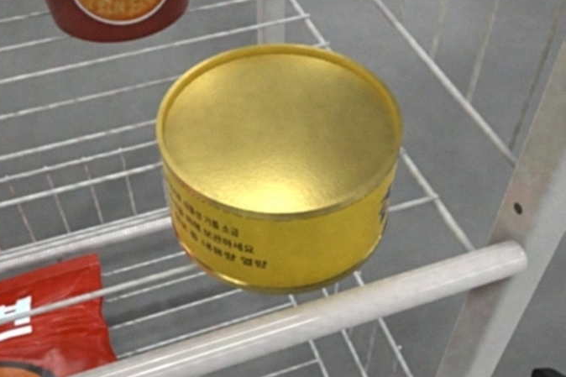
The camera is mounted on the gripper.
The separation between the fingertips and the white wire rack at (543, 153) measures 11 cm.
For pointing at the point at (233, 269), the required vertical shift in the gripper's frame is down.
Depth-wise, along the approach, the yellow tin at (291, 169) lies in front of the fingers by 9 cm.
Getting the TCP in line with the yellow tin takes 1 cm to the right and 0 cm up.
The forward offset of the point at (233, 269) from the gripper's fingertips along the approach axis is 8 cm.
